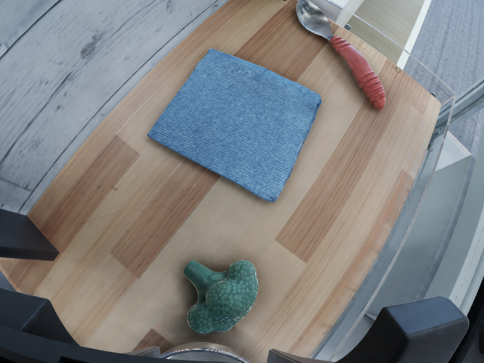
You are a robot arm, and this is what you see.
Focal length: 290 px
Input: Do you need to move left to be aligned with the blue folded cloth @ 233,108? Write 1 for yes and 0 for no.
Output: 0
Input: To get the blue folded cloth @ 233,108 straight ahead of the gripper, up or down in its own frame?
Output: The gripper should go up.
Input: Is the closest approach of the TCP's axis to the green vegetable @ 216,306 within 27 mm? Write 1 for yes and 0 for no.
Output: 1
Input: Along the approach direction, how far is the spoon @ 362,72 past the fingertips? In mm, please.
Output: Roughly 133 mm.
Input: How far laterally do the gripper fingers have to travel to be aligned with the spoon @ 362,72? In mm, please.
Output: Maybe 128 mm right.
